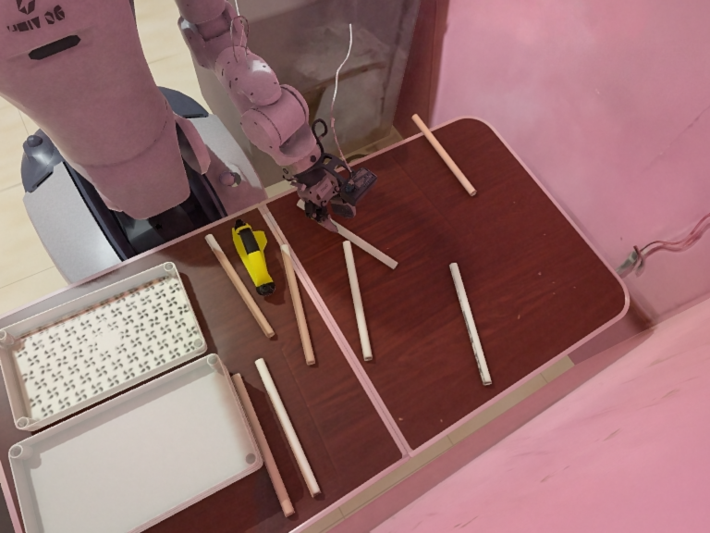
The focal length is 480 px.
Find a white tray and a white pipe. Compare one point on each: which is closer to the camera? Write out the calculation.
White tray: at (96, 448), depth ≈ 71.7 cm
White pipe: at (361, 242), depth ≈ 96.6 cm
Comparison: 71.7 < 96.6
Closer: white tray
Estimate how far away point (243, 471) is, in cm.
70.1
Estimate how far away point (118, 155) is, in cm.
89.1
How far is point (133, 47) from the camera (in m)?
0.760
